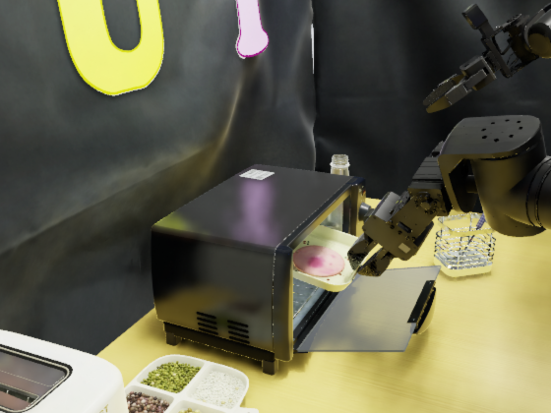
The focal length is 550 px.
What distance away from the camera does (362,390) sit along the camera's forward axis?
779mm

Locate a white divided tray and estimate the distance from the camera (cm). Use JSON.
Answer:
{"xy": [177, 400], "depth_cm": 73.7}

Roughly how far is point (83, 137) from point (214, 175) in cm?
55.8

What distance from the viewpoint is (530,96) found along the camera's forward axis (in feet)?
5.420

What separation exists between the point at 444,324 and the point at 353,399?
252 mm

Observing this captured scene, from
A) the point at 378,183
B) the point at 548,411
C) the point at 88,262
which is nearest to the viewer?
the point at 548,411

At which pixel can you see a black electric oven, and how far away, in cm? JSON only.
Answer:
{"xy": [239, 286], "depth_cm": 78.3}

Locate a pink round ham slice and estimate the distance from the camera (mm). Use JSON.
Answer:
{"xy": [308, 255], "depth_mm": 926}

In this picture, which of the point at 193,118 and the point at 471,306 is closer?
the point at 471,306

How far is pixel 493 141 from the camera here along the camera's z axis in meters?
0.580

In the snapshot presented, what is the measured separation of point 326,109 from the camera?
191.4 cm

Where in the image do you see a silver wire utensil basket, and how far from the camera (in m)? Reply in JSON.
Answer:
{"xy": [475, 263], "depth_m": 1.066}

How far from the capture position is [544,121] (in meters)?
1.669

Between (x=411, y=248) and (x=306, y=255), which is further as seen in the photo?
(x=306, y=255)

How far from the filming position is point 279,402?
75.9cm

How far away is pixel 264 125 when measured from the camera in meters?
1.636

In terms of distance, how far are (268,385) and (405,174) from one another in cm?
123.5

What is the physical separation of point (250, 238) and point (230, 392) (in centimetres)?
21.4

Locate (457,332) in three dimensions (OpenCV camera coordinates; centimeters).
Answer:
(29.8, 20.8, 90.8)

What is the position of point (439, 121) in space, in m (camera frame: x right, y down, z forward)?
(0.534, -0.277, 1.799)

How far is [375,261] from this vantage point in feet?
2.732
